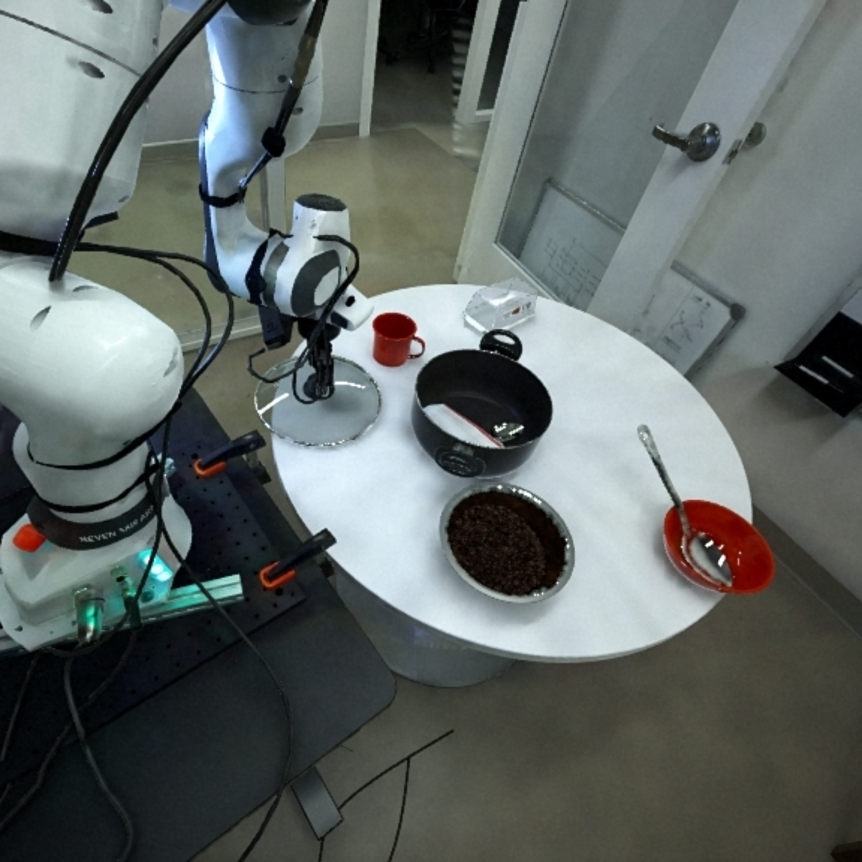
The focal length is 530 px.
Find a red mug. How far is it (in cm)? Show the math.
Pixel: (394, 350)
Edges: (398, 313), (398, 366)
Size in the image = 366 − 313 = 53 px
Real size ≈ 11.2 cm
Depth = focal length × real size ÷ size in the image = 530 × 11.2 ÷ 53 = 112.0 cm
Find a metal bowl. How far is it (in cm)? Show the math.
Pixel: (555, 536)
Edges: (457, 492), (557, 592)
Size in the image = √((557 − 457)² + (592 − 492)²) = 141 px
Real size ≈ 19.9 cm
Depth = focal length × real size ÷ size in the image = 530 × 19.9 ÷ 141 = 74.8 cm
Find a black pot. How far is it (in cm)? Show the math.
Pixel: (476, 395)
Edges: (417, 442), (541, 380)
Size in the image = √((541 − 417)² + (442 − 380)²) = 139 px
Real size ≈ 26.0 cm
Depth = focal length × real size ÷ size in the image = 530 × 26.0 ÷ 139 = 99.1 cm
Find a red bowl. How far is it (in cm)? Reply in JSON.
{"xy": [759, 561], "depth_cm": 84.0}
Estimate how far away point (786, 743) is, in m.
1.392
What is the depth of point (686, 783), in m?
1.313
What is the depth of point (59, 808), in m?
0.530
